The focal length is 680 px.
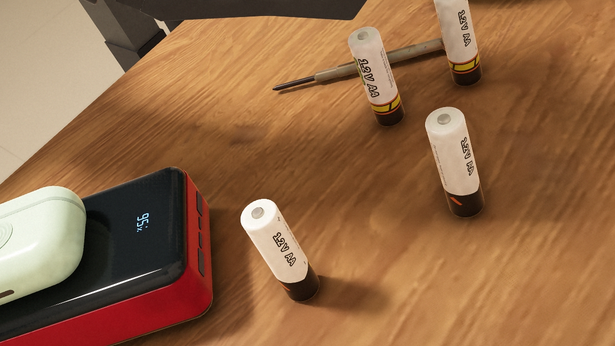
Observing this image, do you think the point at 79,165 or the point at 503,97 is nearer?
the point at 503,97

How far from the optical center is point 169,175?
0.980ft

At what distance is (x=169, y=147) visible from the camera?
0.370 meters

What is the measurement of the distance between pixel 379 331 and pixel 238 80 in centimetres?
19.1

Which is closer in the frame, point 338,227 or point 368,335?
point 368,335

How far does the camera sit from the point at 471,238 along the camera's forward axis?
0.266m

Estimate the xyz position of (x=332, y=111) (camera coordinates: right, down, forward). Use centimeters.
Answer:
(1.3, -3.1, 34.5)

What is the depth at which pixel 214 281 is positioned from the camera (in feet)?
0.969

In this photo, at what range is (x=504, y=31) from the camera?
34.2cm

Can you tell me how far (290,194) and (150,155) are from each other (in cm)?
9.8

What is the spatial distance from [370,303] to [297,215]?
0.200ft

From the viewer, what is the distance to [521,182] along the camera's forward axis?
0.276 meters

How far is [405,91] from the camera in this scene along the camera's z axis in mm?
337

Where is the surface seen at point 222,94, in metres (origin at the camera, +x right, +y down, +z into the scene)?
(-0.048, -0.045, 0.387)

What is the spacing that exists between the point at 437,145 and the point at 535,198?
0.053 m

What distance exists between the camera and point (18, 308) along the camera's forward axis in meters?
0.274

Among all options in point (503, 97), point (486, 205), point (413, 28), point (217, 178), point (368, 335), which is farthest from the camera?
point (413, 28)
